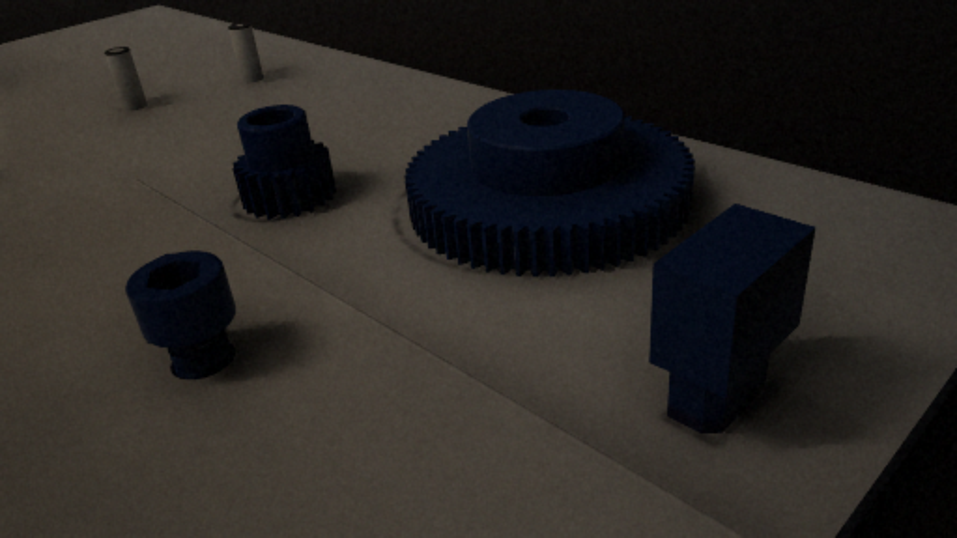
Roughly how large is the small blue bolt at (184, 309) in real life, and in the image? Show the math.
True size ≈ 1.8 cm
Opposite edges: (166, 254), (207, 377)
Size in the image = √((207 − 166)² + (377 − 254)²) = 130 px
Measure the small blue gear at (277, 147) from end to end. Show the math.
True size ≈ 2.6 cm
Opposite edges: (269, 106), (291, 212)
Size in the image = √((291 − 269)² + (212 − 106)²) = 108 px
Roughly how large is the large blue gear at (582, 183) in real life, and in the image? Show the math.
True size ≈ 6.0 cm
Opposite edges: (406, 183), (693, 183)
Size in the image = 693 − 406 = 287 px
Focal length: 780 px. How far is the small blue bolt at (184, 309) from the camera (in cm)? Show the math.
Distance from the camera = focal length × true size / size in the image = 780 × 1.8 / 130 = 10.8 cm
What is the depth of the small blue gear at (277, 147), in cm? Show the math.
Distance from the camera = focal length × true size / size in the image = 780 × 2.6 / 108 = 18.8 cm
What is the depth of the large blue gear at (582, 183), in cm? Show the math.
Distance from the camera = focal length × true size / size in the image = 780 × 6.0 / 287 = 16.3 cm
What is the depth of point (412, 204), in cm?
16.4
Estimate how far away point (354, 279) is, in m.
0.15
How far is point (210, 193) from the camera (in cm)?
19.5
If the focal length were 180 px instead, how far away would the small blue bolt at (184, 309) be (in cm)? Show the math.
Distance from the camera = focal length × true size / size in the image = 180 × 1.8 / 130 = 2.5 cm
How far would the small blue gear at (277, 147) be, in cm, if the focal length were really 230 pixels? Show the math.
Distance from the camera = focal length × true size / size in the image = 230 × 2.6 / 108 = 5.5 cm
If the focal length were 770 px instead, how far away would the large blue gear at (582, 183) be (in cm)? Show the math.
Distance from the camera = focal length × true size / size in the image = 770 × 6.0 / 287 = 16.1 cm
